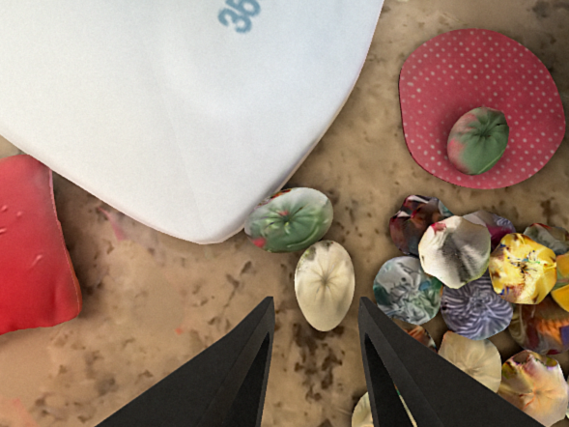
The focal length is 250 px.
(1) Which of the red dotted fabric circle at (452, 61) and the green fabric yo-yo at (487, 133) is the camera farther from?
Solution: red dotted fabric circle
(2) Which of pixel (551, 315) and pixel (480, 51) is the camera farther from?
Solution: pixel (480, 51)
(3) Which of pixel (418, 353) and pixel (250, 290) is the camera farther from?
Solution: pixel (250, 290)
(4) Depth estimate for pixel (490, 194), please. In meters, please. No need to be exact. Leave out the unit.
Solution: 0.13
(5) depth from camera for pixel (133, 256)
In meters, please. No need to be exact. Leave out the unit.
Solution: 0.15
